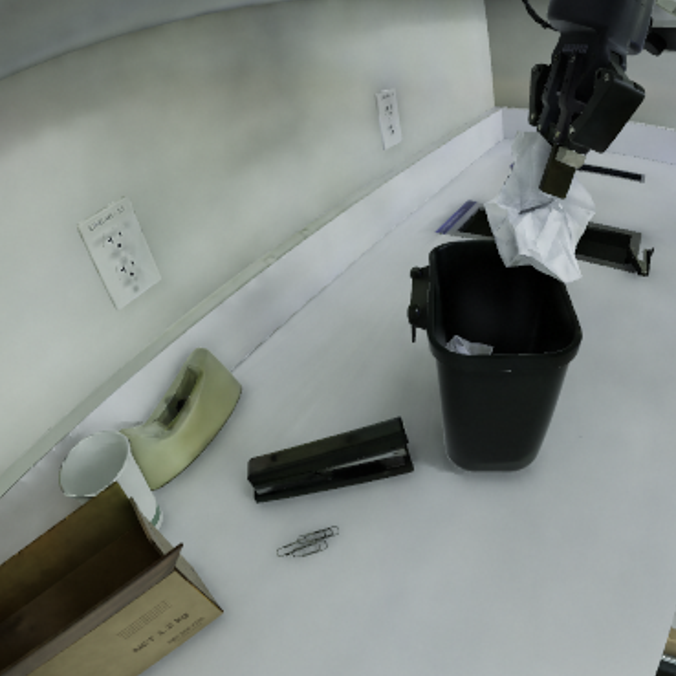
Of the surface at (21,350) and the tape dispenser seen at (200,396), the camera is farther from the tape dispenser seen at (200,396).
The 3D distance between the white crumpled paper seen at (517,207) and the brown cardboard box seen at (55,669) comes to 20.4 inches.
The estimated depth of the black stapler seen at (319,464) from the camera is 17.4 inches.
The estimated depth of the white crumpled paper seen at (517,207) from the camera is 13.5 inches.
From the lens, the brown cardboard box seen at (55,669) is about 10.0 inches away.
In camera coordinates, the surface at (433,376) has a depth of 22.2 inches.
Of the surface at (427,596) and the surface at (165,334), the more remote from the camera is the surface at (165,334).
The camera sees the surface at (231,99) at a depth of 22.0 inches.
